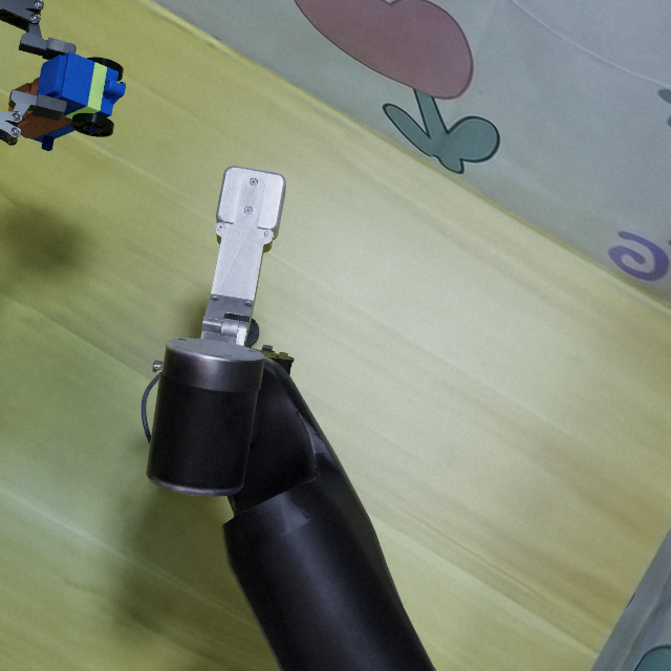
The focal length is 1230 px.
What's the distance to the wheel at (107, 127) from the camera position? 0.789 m
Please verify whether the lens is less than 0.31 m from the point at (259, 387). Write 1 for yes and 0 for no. 0
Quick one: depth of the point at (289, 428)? 0.740 m
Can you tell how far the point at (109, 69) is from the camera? 0.790 m
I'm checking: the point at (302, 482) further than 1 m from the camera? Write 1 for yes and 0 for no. 0
